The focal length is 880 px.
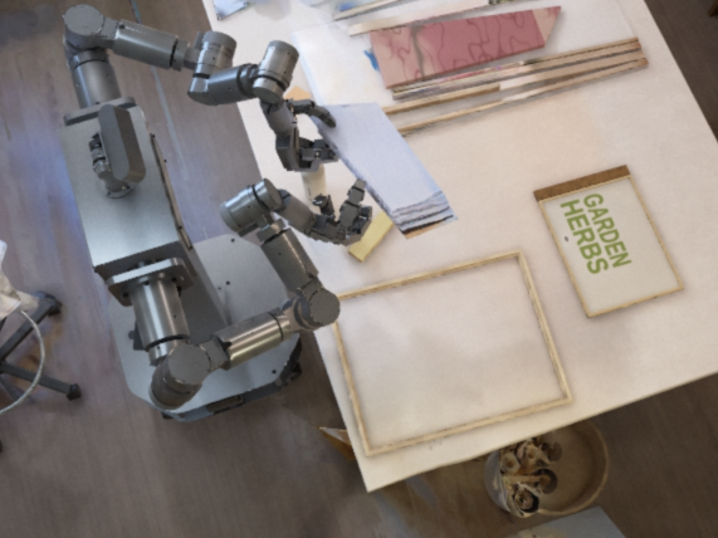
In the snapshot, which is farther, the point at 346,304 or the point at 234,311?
the point at 234,311

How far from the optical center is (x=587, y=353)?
7.184 feet

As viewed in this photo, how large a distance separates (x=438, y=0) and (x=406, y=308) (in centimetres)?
91.7

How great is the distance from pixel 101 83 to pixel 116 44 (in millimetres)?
90

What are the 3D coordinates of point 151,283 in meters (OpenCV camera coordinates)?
(-0.412, 0.029, 1.742)

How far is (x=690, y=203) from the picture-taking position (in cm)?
232.1

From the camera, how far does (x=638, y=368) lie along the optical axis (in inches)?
85.76

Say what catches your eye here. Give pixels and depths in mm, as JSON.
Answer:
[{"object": "red panel", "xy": [491, 33], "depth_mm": 2434}, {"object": "wood strip", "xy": [552, 73], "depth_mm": 2413}]

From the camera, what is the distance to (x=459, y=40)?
7.954 feet

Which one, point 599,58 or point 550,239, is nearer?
point 550,239

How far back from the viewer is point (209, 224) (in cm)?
328.5

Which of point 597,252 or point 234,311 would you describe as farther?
point 234,311

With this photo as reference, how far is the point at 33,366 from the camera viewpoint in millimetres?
3110

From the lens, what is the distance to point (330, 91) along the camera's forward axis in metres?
2.402

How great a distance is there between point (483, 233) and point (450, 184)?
0.528 feet

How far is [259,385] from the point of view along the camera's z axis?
105.77 inches

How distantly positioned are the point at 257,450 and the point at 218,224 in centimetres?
85.4

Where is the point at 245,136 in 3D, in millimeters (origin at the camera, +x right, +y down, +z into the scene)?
(-438, -514, 3401)
